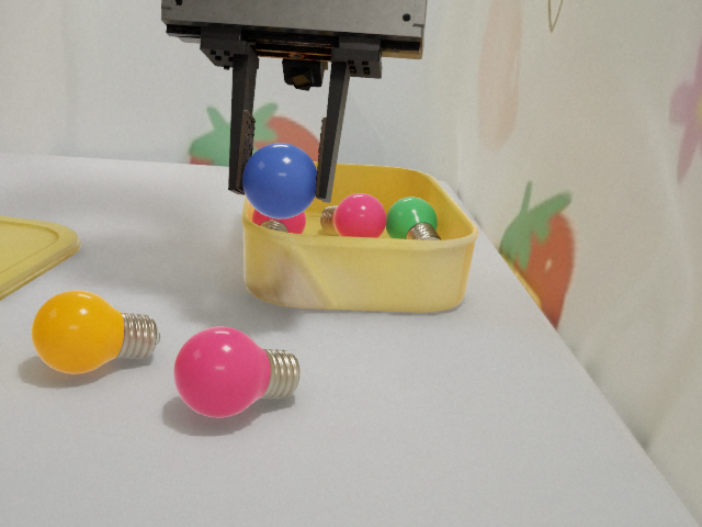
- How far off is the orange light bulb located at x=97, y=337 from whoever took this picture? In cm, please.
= 39.0
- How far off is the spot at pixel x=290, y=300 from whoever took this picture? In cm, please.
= 51.0
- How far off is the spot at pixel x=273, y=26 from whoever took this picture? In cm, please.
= 43.1
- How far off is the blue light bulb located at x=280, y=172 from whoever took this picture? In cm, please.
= 42.6
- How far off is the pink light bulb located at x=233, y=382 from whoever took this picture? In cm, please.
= 35.5
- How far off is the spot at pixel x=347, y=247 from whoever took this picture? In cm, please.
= 49.8
